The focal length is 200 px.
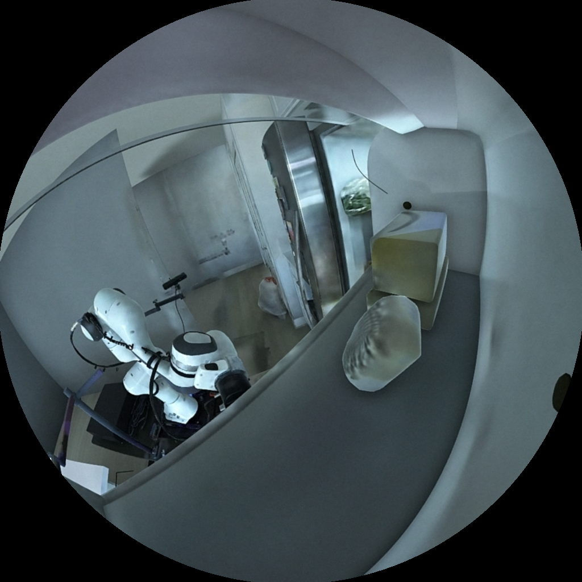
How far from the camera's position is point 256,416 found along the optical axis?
9.6 cm

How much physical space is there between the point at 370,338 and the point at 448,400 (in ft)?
0.198

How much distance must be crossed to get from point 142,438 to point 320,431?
133.6cm

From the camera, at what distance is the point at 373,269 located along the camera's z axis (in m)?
0.126

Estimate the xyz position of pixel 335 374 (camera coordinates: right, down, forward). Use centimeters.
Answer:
(2.6, 4.9, 10.9)

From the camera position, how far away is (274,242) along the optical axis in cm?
185.5

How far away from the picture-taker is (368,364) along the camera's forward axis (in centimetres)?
7.7

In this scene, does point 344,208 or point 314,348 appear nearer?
point 314,348

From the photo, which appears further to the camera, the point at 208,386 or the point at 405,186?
the point at 208,386

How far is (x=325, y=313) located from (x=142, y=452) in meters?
1.258

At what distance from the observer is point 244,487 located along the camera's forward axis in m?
0.061

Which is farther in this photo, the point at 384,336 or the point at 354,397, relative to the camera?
the point at 354,397

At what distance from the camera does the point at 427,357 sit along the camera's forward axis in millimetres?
96

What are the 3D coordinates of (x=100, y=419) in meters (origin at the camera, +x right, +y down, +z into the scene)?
(-0.815, 0.549, 0.461)

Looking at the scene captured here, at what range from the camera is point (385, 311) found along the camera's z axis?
82mm

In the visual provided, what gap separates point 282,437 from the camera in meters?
0.083

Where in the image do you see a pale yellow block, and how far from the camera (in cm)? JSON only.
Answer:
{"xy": [411, 266], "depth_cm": 10.4}

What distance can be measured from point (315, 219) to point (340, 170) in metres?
0.174
